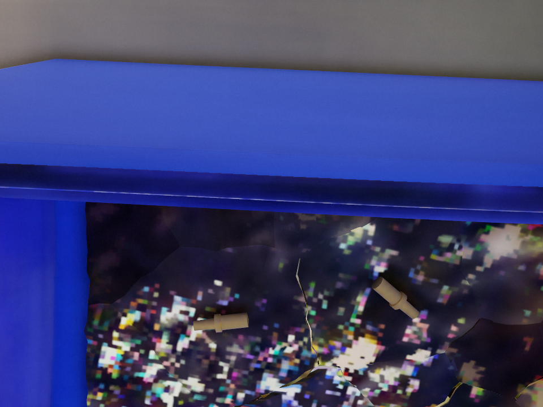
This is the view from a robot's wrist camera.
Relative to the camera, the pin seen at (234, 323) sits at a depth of 13 cm.
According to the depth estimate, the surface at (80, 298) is 14 cm from the camera.
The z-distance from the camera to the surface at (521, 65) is 13 cm.
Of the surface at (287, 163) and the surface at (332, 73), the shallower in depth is the surface at (287, 163).
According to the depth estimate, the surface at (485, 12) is 12 cm from the camera.
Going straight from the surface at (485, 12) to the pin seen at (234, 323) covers 6 cm.
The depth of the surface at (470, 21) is 12 cm.
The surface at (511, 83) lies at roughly 12 cm from the camera.
